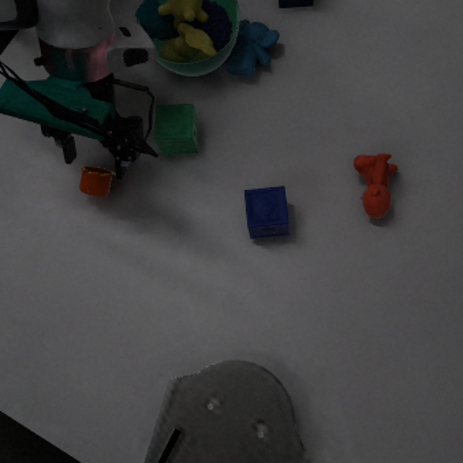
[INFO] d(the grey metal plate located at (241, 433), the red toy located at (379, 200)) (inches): 13.4
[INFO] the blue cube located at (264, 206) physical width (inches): 2.1
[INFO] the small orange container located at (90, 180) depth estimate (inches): 32.8
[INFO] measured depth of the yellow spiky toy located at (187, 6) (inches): 32.5
